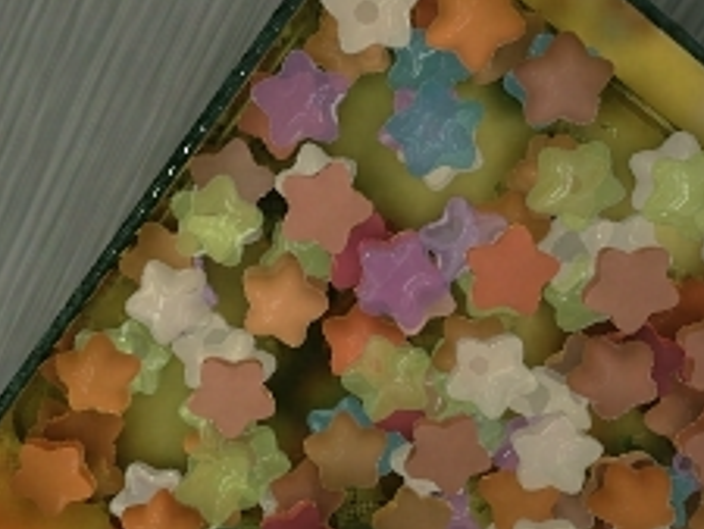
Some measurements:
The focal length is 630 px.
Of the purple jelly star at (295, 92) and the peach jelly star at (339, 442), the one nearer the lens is the purple jelly star.
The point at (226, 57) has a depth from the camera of 143 mm.
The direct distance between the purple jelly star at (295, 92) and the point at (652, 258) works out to 85 mm.
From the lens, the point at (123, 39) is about 138 mm away.
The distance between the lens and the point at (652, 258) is 146 mm.
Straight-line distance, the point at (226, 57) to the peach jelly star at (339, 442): 95 mm.
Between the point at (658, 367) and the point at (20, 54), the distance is 171 mm.
